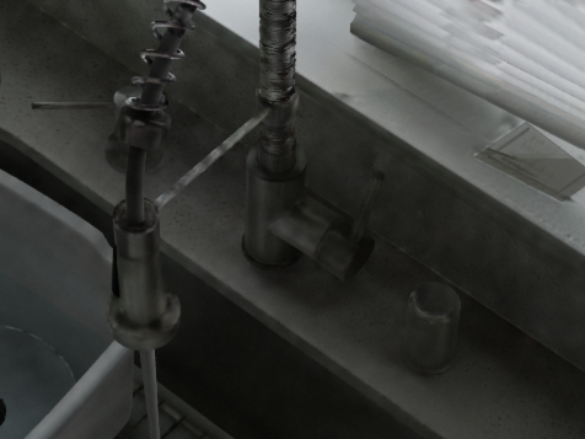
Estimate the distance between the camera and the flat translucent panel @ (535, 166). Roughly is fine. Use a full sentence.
From the viewpoint of this photo, the flat translucent panel @ (535, 166) is 1.5 meters away.
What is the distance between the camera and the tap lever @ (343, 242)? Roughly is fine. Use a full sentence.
The distance between the lens and the tap lever @ (343, 242) is 1.5 meters.
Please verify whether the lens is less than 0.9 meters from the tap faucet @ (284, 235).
No
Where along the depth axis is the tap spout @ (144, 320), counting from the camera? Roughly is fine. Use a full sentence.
The tap spout @ (144, 320) has a depth from the camera of 1.3 meters.
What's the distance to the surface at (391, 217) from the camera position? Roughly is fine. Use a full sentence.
Along the camera's viewing axis, the surface at (391, 217) is 1.6 meters out.
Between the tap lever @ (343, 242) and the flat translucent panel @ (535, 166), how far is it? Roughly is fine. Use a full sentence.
distance from the flat translucent panel @ (535, 166) to the tap lever @ (343, 242) is roughly 0.2 meters
